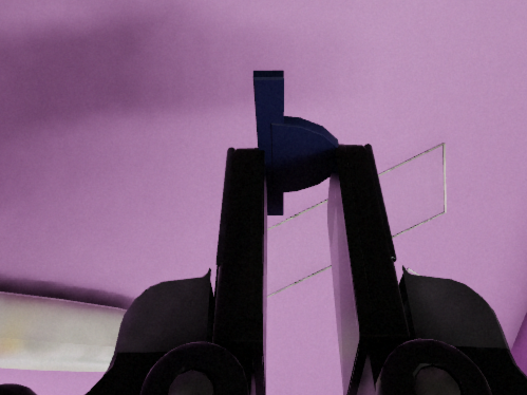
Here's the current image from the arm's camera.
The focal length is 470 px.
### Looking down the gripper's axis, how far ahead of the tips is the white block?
32 millimetres.

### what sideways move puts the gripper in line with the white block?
Left: 108 millimetres.

